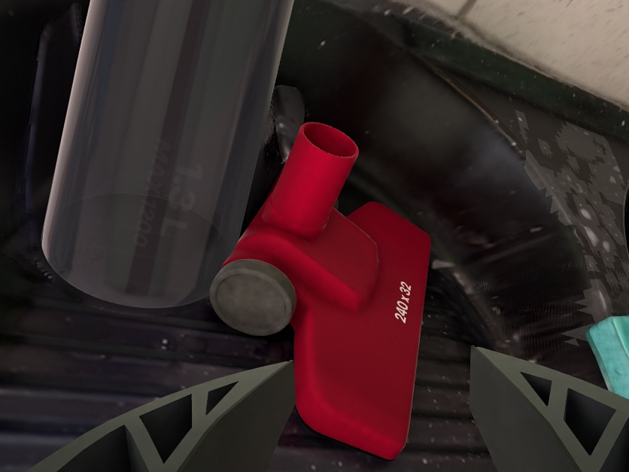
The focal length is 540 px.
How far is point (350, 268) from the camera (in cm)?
37.6
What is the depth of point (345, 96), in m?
0.505
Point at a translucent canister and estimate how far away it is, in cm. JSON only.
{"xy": [162, 238], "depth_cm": 29.5}
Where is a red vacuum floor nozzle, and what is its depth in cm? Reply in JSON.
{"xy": [308, 247], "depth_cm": 35.7}
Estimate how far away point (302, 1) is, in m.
0.451
